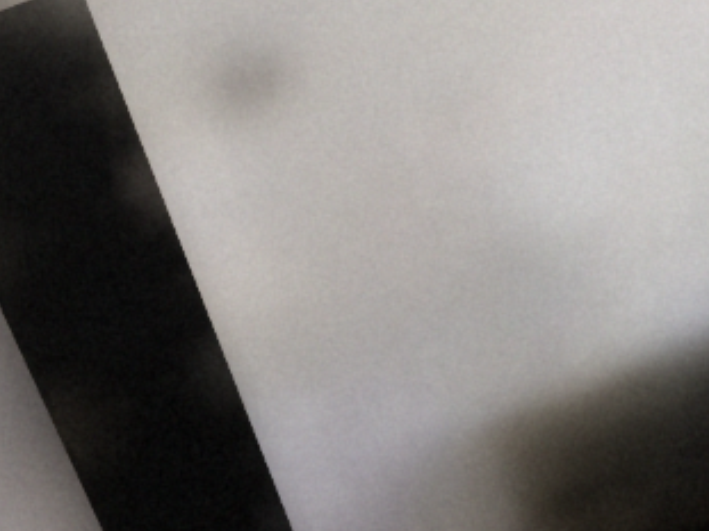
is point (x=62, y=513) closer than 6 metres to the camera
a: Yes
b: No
a
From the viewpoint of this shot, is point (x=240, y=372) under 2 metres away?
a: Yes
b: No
b
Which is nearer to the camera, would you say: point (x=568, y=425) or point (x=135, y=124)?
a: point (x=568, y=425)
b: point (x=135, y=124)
b
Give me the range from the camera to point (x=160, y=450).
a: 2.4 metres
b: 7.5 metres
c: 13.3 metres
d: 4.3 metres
d
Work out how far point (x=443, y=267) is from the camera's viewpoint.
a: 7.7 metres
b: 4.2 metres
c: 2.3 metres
b
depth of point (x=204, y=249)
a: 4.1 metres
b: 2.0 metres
a
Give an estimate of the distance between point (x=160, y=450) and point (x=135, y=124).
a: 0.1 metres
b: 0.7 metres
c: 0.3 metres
b
